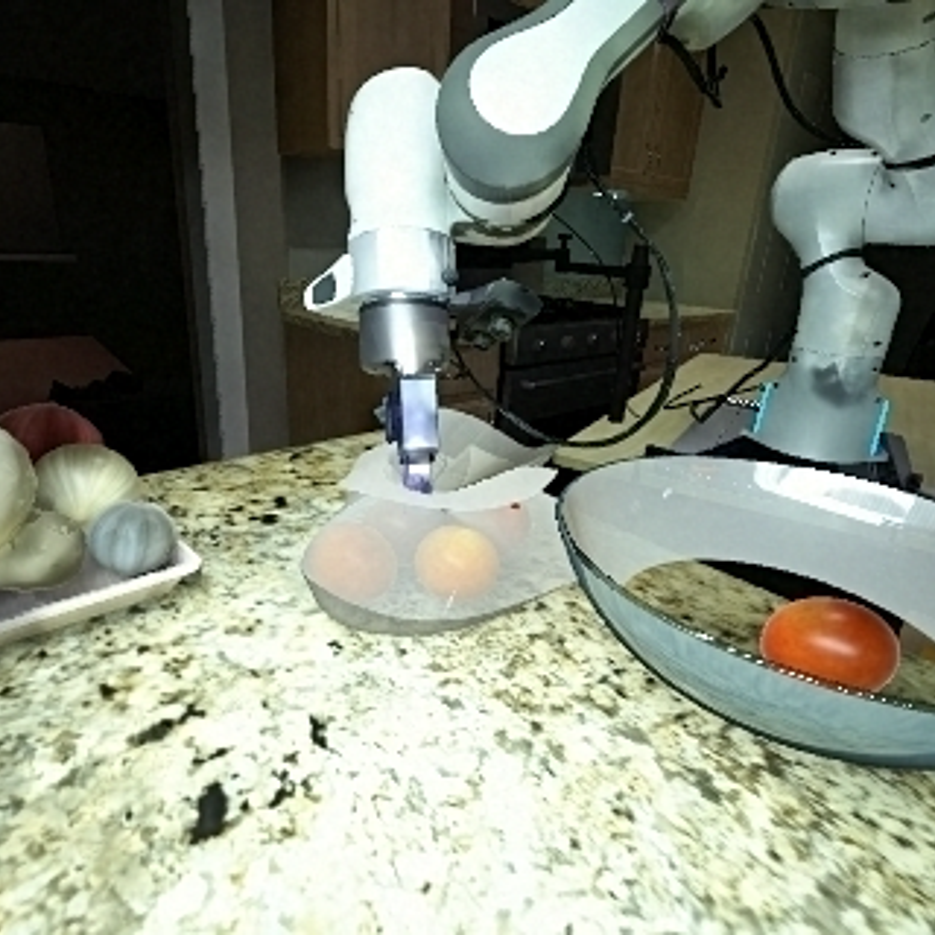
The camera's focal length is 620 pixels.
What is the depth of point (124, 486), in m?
0.494
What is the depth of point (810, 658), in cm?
34.5
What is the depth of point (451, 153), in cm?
41.2
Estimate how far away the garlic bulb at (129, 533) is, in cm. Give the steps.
Real size ~ 5.3 cm
Endpoints: (105, 510), (160, 564)
Size in pixels = sqrt((160 - 105)**2 + (564 - 510)**2) = 77 px
Depth = focal length * real size / size in pixels = 620 * 5.3 / 77 = 42.7 cm
